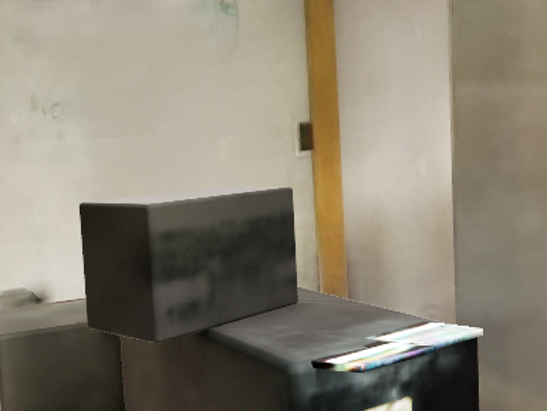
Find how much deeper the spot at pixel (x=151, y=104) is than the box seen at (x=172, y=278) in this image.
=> 0.57 meters.
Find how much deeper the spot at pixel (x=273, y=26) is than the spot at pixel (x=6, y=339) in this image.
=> 0.42 meters.
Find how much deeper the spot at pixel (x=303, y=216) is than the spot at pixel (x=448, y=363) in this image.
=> 0.66 meters.
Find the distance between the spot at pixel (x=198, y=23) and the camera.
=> 1.26 meters.
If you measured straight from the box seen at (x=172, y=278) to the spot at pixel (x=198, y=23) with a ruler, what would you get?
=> 0.68 meters.
